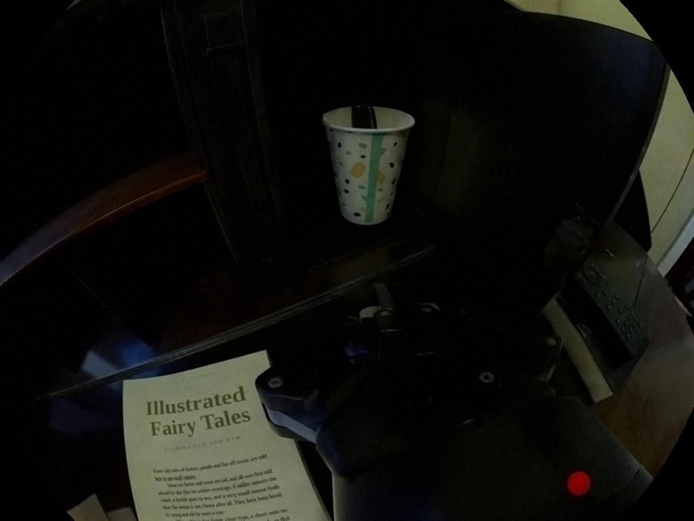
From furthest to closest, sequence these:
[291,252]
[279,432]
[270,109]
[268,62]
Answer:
[270,109] > [268,62] > [291,252] > [279,432]

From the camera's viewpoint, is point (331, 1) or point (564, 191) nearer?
point (564, 191)

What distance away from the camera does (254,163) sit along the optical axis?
0.137 m

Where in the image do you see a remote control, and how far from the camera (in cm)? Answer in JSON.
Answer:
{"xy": [615, 328], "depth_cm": 12.4}

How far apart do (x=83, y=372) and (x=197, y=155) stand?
0.264 metres

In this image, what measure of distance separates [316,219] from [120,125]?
307 mm

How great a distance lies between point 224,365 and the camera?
0.160 m

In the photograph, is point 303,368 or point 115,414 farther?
point 115,414

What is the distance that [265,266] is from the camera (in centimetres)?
19.6

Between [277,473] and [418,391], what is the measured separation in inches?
4.52

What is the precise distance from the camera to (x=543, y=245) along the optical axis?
0.118 metres

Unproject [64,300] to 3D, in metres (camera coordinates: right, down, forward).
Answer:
(-0.319, 0.045, 0.163)

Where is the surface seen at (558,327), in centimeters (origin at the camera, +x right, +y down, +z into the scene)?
(19.6, 6.2, 17.8)

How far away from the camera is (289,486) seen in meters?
0.107

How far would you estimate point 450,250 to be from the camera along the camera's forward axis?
233 mm

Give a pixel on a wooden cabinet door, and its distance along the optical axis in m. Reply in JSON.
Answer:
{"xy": [588, 127], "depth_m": 0.070}

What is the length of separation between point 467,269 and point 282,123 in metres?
0.324

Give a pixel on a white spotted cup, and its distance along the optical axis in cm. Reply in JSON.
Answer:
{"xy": [356, 153], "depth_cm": 21.0}

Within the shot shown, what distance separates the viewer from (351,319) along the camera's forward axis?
0.121 m

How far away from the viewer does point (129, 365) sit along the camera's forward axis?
0.167 metres
